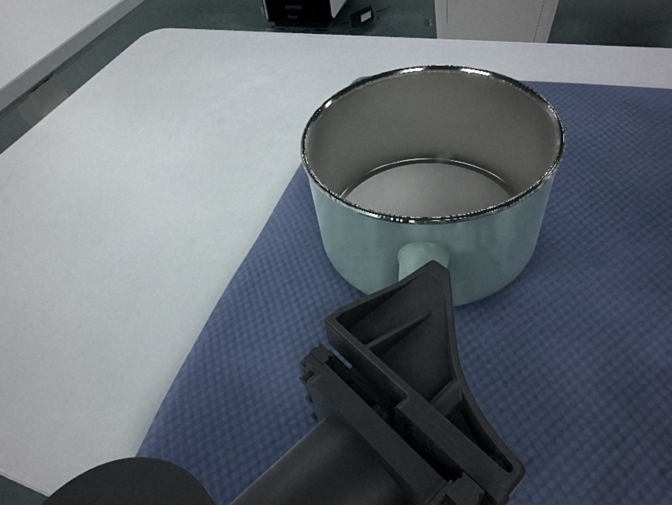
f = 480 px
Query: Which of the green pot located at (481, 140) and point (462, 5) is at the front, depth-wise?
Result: the green pot located at (481, 140)
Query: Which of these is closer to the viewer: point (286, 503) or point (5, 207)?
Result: point (286, 503)
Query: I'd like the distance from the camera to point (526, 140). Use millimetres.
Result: around 351 mm
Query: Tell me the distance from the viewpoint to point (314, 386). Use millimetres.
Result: around 200 mm
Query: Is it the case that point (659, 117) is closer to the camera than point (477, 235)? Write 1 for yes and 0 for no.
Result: 0
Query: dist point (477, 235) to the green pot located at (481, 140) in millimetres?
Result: around 150 mm
